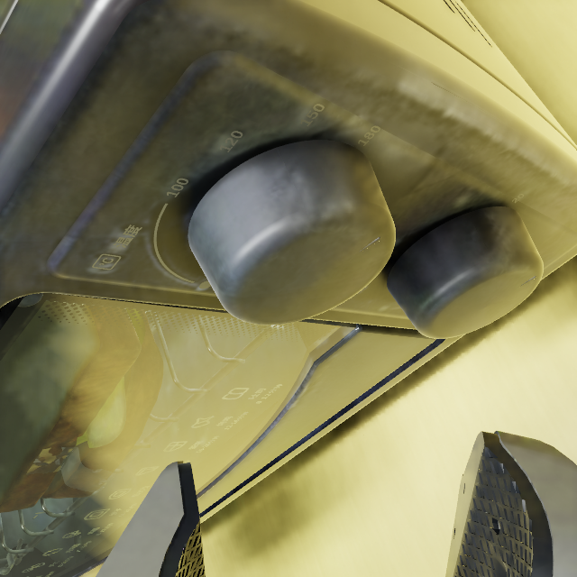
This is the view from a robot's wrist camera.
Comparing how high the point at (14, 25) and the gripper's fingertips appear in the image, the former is higher.
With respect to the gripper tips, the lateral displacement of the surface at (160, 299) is 3.5 cm to the left.
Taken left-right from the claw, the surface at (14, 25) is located 4.8 cm to the left.
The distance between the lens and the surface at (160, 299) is 14.2 cm.
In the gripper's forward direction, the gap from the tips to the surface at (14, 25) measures 1.4 cm.
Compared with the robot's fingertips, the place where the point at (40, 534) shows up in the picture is lower.
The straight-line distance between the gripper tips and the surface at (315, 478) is 18.0 cm.
